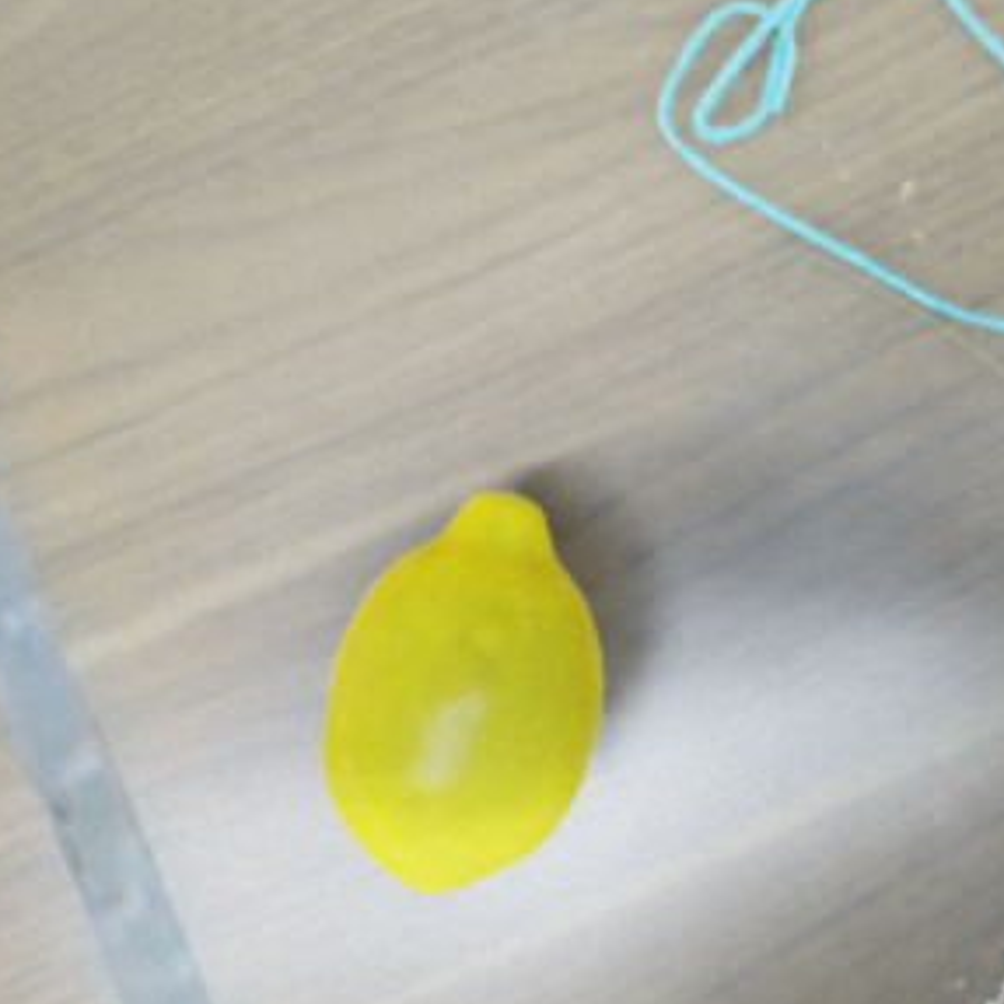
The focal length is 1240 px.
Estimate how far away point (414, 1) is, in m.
0.311
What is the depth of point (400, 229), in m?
0.309
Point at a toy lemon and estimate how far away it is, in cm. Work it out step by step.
Position in the image: (502, 627)
Edge pixels: (461, 510), (461, 887)
Span in the image = 887 − 510 = 377 px
Physical span ≈ 7.9 cm
Depth = focal length × physical span / span in the image = 1240 × 7.9 / 377 = 26.0 cm
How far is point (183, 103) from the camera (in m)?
0.311
